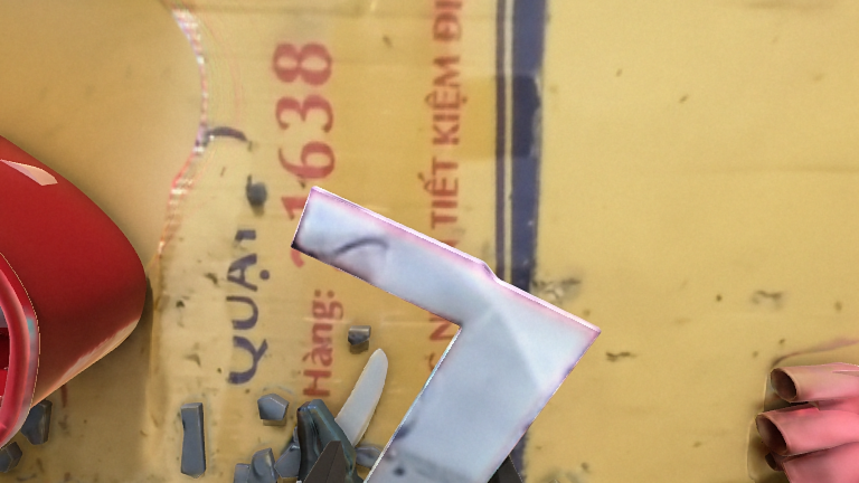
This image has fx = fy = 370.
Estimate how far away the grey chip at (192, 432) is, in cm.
23.7
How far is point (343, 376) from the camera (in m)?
0.230
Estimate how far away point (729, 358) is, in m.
0.237
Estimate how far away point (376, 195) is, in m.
0.221
